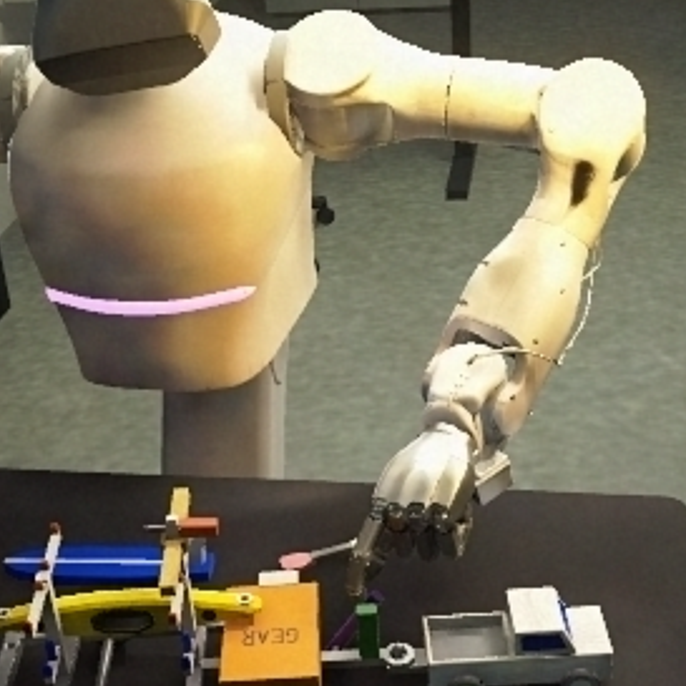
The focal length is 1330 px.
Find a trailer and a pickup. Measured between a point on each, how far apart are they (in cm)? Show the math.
Trailer: pixel (257, 657), depth ≈ 125.2 cm
Pickup: pixel (569, 652), depth ≈ 125.1 cm
Offset across the image ≈ 29.4 cm
Depth offset = 125.2 − 125.1 = 0.1 cm
Straight-line distance = √(offset across the image² + depth offset²) = √(29.4² + 0.1²) = 29.4 cm
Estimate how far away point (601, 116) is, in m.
1.354
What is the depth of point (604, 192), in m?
1.357
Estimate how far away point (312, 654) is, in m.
1.248
